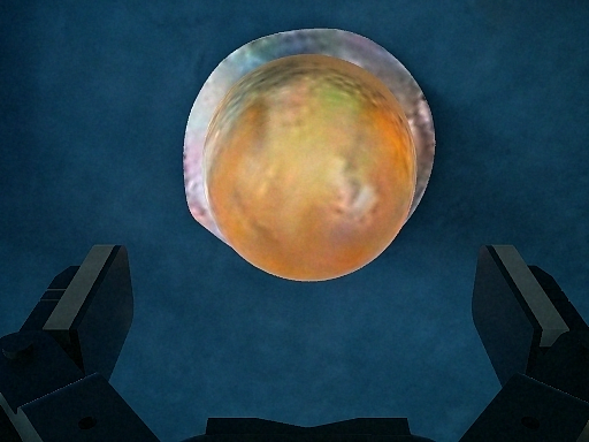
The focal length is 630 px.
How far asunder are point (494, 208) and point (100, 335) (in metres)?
0.162

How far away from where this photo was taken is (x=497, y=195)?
23.8 cm

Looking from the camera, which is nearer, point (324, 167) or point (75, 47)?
point (324, 167)

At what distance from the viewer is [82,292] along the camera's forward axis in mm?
129

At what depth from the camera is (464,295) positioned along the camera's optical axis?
10.13 inches

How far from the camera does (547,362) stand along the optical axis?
107 mm

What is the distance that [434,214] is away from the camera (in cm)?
24.2

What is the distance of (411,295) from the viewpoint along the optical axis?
0.257 meters

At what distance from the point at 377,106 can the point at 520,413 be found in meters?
0.122

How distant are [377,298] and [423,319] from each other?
0.073 feet

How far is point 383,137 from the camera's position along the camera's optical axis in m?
0.189

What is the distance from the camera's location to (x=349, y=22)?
212 mm

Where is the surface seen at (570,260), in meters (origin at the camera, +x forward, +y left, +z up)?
(0.250, -0.109, -0.016)

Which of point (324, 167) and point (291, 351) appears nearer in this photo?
point (324, 167)

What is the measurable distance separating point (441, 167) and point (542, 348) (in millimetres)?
123

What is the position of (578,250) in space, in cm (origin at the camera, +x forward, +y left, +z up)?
(24.8, -11.2, -1.2)

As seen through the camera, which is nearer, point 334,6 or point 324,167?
point 324,167
